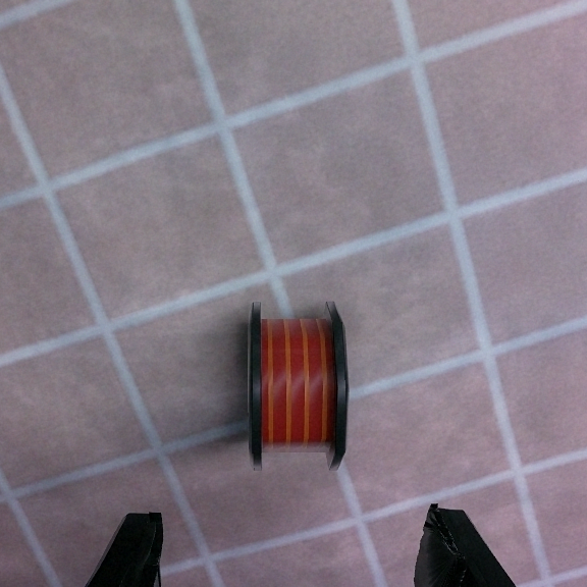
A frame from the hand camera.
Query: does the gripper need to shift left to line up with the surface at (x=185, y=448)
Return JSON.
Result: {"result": true}
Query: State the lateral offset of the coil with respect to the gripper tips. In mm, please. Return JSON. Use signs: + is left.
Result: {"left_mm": -3}
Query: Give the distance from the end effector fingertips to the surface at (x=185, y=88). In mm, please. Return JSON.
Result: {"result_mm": 106}
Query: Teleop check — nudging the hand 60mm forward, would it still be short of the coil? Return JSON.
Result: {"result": false}
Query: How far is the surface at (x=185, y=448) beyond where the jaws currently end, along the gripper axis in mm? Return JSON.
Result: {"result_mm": 55}
